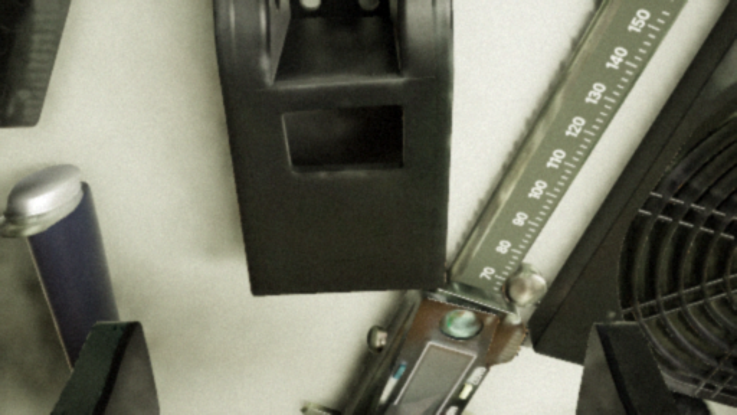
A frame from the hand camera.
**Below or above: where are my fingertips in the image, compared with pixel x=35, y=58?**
In the image, the fingertips are below pixel x=35, y=58.

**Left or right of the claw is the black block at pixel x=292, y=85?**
It's left for the black block.

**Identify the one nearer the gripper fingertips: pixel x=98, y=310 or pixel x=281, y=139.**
The closer one is pixel x=281, y=139.

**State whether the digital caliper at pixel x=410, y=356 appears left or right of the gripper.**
The answer is right.

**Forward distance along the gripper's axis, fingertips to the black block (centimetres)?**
Approximately 3.9 centimeters.

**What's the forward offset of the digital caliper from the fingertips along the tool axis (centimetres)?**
Still 6.9 centimeters.

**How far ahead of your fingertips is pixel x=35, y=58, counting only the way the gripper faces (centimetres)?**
Roughly 6.1 centimeters ahead of the tips.

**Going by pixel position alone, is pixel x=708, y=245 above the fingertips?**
Yes.

